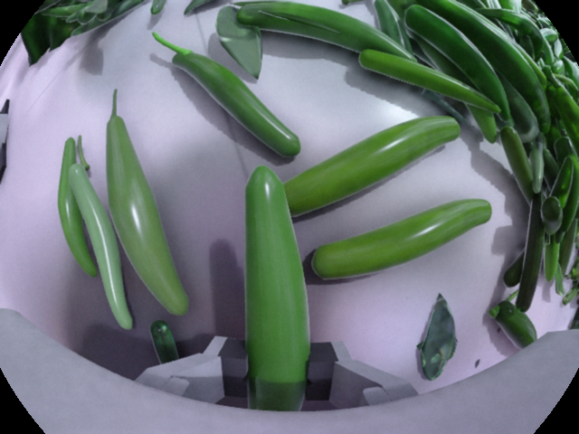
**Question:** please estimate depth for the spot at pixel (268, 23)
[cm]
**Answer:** 9.9 centimetres

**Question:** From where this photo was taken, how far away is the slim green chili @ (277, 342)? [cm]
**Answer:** 5.8 centimetres

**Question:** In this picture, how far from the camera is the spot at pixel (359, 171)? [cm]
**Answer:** 9.0 centimetres

